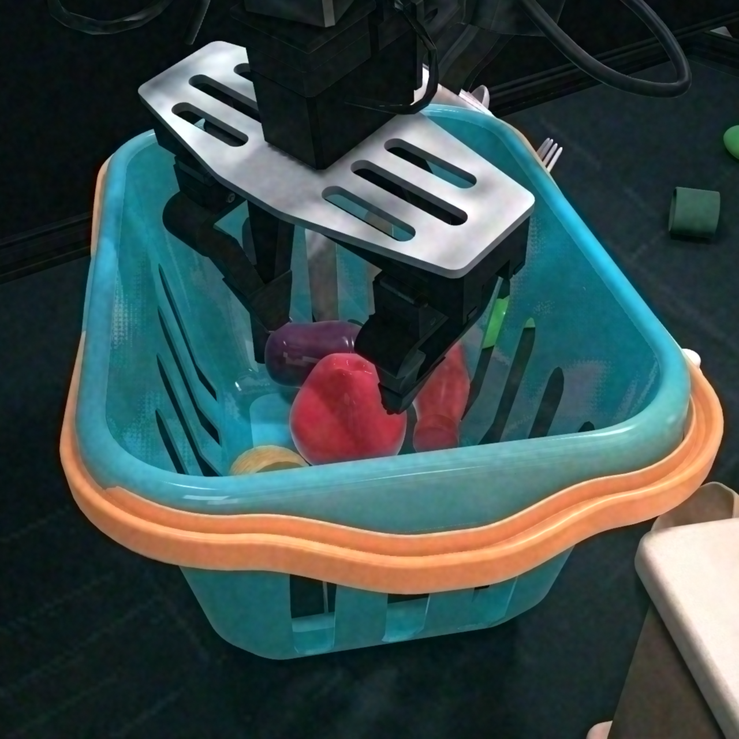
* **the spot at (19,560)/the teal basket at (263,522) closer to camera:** the teal basket at (263,522)
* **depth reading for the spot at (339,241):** 28.6 cm
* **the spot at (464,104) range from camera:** 43.3 cm
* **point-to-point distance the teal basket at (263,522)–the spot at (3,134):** 38.9 cm
